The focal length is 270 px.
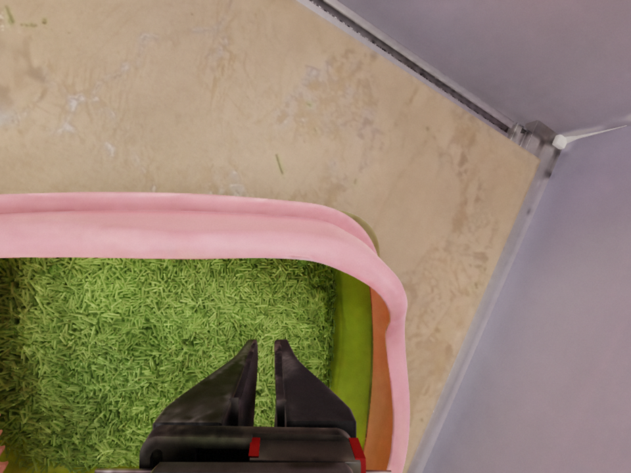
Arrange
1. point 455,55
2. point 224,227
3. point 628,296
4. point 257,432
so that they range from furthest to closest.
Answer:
point 455,55 > point 628,296 > point 224,227 > point 257,432

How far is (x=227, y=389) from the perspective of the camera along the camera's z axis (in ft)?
0.319

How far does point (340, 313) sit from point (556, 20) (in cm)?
34.4

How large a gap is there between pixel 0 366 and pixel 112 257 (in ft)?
0.712

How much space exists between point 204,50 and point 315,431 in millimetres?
312

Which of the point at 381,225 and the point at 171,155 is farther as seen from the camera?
the point at 381,225

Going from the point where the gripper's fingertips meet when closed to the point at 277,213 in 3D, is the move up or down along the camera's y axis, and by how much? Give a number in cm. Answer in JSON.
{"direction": "up", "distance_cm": 9.2}

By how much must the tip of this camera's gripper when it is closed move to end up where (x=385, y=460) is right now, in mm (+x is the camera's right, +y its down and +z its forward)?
(77, 88, 50)

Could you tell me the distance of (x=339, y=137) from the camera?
0.305 metres

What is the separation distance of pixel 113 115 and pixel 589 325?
52.2 cm

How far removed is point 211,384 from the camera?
100mm

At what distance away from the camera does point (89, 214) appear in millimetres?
145

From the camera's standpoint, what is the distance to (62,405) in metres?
0.216

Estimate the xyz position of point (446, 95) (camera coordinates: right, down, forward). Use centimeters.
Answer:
(15.7, -17.6, 36.7)

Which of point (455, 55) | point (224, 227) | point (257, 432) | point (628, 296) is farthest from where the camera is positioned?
point (455, 55)

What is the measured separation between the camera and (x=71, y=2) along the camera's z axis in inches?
8.29

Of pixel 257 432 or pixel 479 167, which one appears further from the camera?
pixel 479 167

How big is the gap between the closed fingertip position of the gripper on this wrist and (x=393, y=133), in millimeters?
281

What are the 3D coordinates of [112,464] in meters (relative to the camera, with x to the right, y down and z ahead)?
(-0.201, 0.224, 0.239)

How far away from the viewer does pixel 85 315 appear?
214 mm

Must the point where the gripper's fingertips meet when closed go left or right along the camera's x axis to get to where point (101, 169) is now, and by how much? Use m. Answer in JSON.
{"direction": "left", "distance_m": 0.172}

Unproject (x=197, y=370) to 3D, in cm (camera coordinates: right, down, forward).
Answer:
(-11.5, 12.7, 24.4)

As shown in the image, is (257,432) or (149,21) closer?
(257,432)

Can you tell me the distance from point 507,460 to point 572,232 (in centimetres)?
27.5

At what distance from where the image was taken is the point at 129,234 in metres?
0.122

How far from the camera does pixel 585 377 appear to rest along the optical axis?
12.36 inches

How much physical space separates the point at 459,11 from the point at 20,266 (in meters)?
0.489
